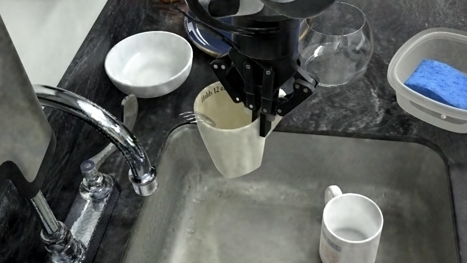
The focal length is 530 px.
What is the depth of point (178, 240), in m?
0.81
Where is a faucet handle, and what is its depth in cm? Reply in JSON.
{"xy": [87, 169], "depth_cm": 65.6}
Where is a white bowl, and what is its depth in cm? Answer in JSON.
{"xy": [171, 59], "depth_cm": 88.1}
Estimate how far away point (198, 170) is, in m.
0.87
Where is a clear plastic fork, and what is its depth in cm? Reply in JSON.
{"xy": [194, 113], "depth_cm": 62.5}
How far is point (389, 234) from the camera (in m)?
0.81
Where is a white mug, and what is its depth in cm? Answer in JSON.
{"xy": [355, 233], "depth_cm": 80.4}
